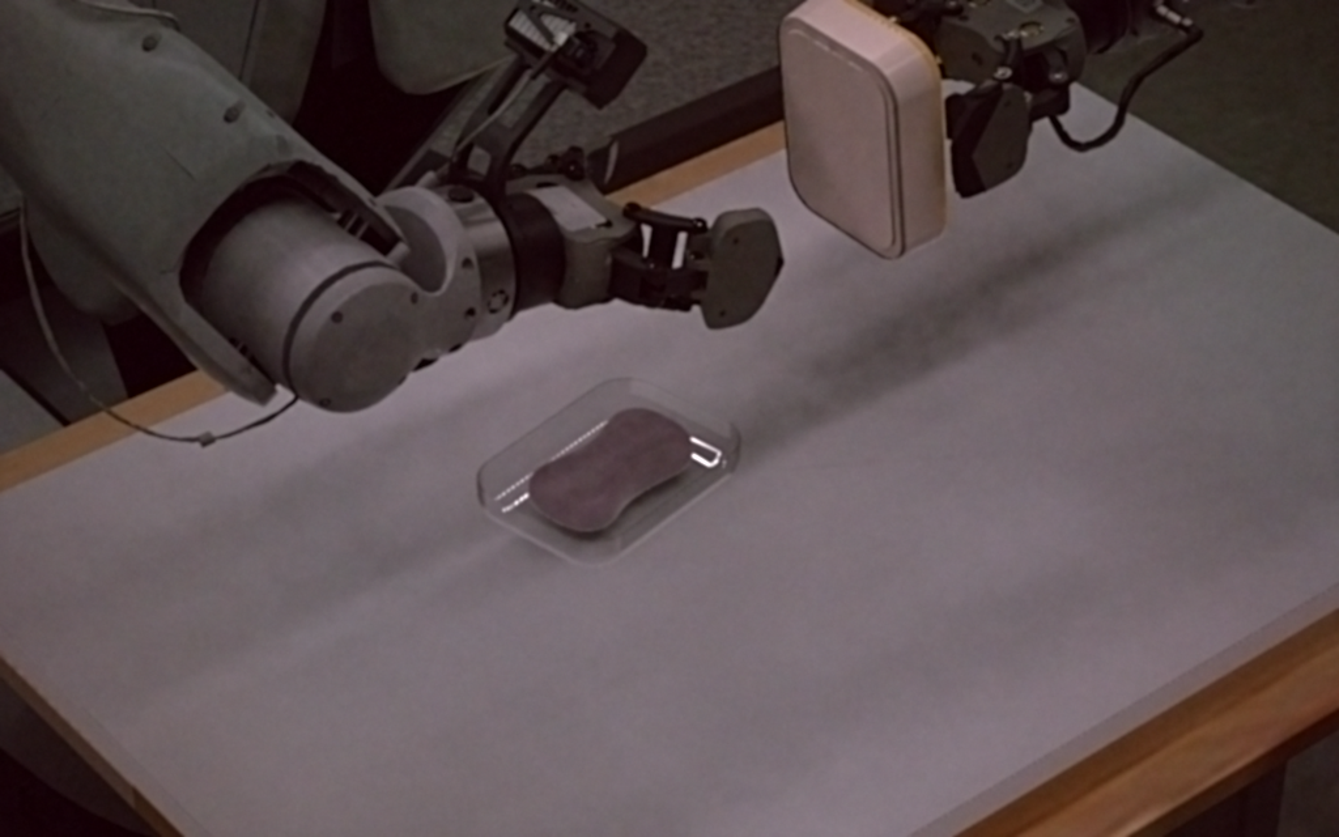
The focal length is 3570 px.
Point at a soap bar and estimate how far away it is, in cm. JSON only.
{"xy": [583, 487], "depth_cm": 185.4}
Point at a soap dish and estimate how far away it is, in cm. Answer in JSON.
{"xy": [853, 60], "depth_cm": 178.7}
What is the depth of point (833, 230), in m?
2.11
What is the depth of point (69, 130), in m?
1.59
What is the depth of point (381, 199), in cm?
168.6
